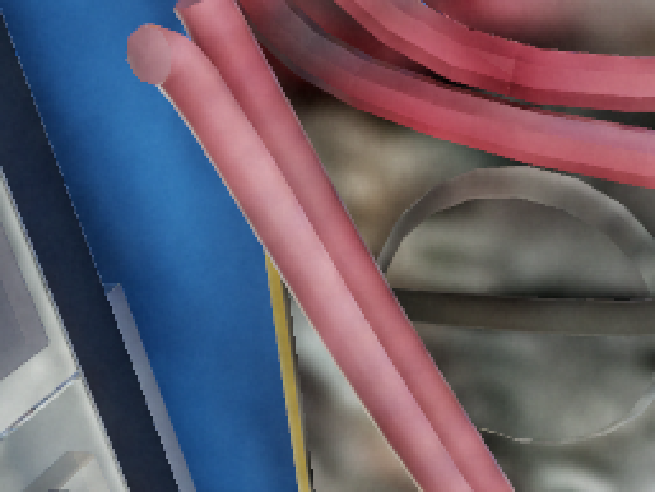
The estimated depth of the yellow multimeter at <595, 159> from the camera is 10.8 cm.
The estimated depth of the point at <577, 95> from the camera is 10.9 cm.
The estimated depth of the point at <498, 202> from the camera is 12.7 cm.
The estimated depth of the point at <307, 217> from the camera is 12.3 cm.
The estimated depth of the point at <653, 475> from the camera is 14.4 cm.
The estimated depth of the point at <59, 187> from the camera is 22.8 cm.
